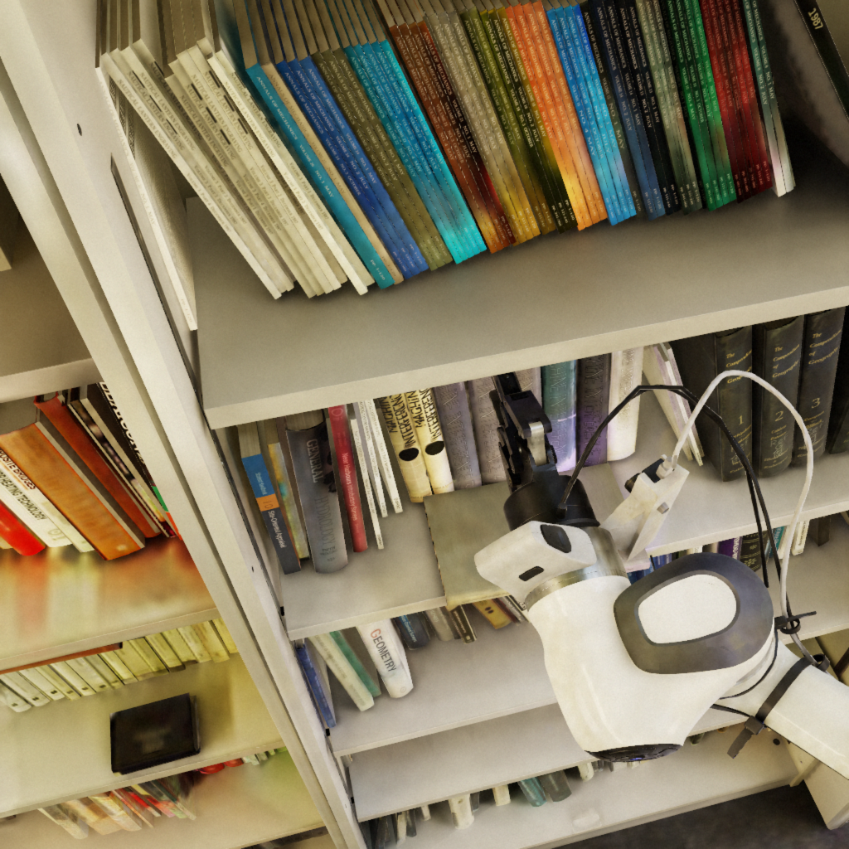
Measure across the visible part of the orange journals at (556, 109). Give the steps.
True span ≈ 2.7 cm
Endpoints: (541, 115), (572, 104)
Span in pixels = sqrt((572 - 541)^2 + (115 - 104)^2) = 33 px
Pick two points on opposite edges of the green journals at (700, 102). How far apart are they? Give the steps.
True span ≈ 2.8 cm
Endpoints: (685, 106), (717, 99)
Span in pixels = sqrt((717 - 685)^2 + (106 - 99)^2) = 33 px
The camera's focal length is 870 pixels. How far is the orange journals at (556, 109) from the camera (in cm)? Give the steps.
Distance = focal length * true span / span in pixels = 870 * 2.7 / 33 = 71.2 cm
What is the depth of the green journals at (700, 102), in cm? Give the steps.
Distance = focal length * true span / span in pixels = 870 * 2.8 / 33 = 73.8 cm
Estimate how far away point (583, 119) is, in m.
0.731
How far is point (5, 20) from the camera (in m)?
0.418
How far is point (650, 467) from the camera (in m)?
0.701
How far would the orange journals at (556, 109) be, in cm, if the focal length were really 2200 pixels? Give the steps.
Distance = focal length * true span / span in pixels = 2200 * 2.7 / 33 = 180.0 cm
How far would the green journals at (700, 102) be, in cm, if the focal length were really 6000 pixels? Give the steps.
Distance = focal length * true span / span in pixels = 6000 * 2.8 / 33 = 509.1 cm
